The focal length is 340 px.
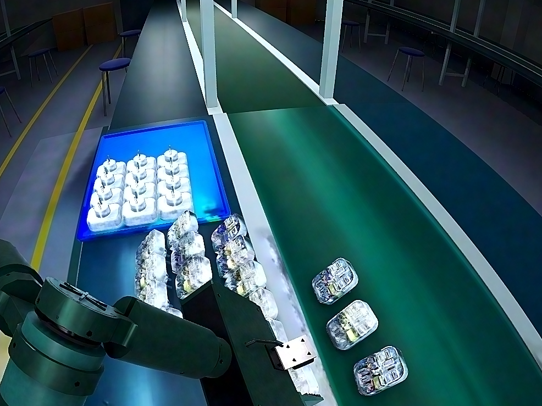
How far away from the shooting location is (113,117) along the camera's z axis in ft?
3.86

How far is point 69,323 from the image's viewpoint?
149 millimetres

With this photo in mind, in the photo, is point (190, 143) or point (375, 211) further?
point (190, 143)

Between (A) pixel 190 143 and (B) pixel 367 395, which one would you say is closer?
(B) pixel 367 395

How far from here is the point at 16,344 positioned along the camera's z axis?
0.14 m

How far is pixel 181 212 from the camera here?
74.5cm

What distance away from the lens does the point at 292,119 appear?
3.875 ft

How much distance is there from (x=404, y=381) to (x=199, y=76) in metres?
1.47

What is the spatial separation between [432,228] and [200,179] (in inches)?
23.59

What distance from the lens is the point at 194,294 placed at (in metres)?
0.32

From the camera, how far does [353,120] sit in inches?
46.80

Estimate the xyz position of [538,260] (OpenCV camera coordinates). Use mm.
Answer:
(692, 144, 683)

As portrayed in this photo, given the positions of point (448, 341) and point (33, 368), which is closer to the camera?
point (33, 368)

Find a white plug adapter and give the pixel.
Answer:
[136, 212]

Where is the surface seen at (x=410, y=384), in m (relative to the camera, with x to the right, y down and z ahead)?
(0.234, 0.299, 0.478)

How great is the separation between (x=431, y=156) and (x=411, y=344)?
2.267 ft

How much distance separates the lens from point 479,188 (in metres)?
0.91

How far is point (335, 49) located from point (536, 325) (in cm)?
112.2
